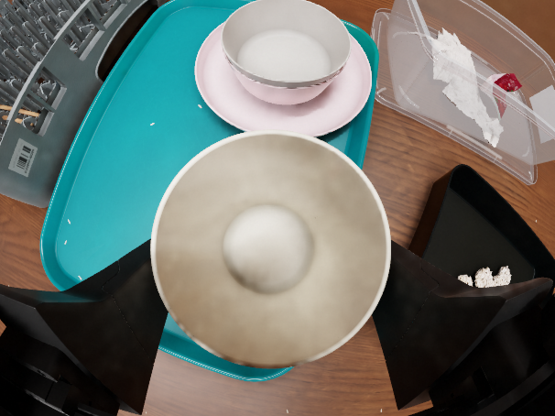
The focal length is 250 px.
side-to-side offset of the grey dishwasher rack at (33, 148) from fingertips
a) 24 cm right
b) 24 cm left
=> b) 24 cm left
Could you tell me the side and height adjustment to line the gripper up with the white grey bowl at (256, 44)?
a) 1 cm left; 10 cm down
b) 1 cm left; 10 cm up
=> b) 1 cm left; 10 cm up
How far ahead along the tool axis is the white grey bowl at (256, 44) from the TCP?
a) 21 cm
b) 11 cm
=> a) 21 cm
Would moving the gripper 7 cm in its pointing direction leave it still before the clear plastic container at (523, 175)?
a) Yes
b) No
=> a) Yes
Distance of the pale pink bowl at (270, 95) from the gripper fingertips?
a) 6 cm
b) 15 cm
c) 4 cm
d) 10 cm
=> b) 15 cm
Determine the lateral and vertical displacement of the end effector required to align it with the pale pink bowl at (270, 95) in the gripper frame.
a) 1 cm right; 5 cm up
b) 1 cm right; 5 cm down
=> a) 1 cm right; 5 cm up
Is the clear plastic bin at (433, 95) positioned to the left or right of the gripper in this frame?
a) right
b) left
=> a) right
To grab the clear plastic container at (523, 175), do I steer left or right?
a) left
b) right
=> b) right
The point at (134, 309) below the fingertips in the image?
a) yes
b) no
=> a) yes
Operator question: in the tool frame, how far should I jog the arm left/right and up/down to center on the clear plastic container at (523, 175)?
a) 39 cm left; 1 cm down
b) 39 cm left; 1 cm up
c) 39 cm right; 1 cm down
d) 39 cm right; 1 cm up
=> c) 39 cm right; 1 cm down
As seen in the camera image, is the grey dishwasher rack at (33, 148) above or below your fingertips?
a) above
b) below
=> a) above
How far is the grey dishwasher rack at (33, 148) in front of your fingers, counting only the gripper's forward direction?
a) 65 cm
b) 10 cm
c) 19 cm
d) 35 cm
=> b) 10 cm
